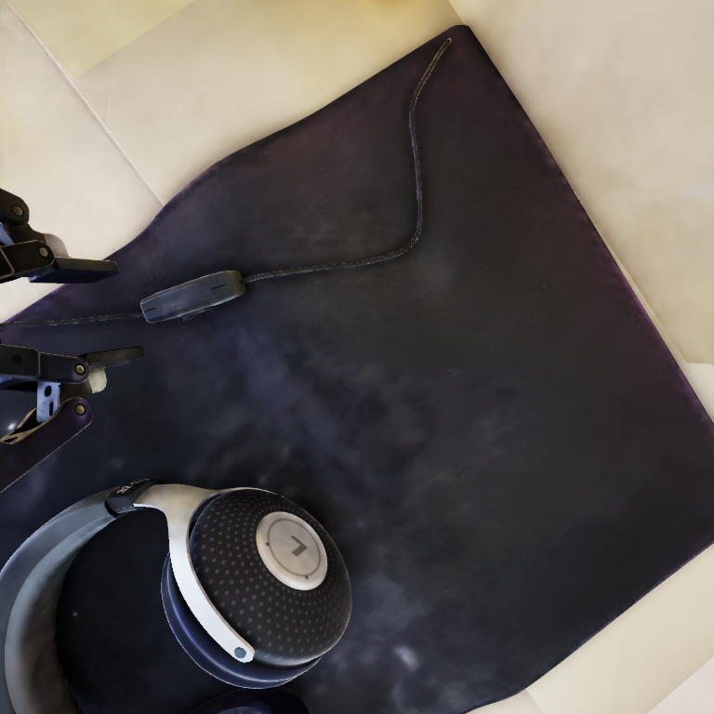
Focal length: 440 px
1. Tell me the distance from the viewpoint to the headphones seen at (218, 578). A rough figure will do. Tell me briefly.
Roughly 22 cm from the viewpoint.
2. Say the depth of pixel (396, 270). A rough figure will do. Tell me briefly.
About 29 cm from the camera.
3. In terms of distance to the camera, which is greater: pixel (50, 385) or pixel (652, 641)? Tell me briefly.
Pixel (652, 641), by depth.
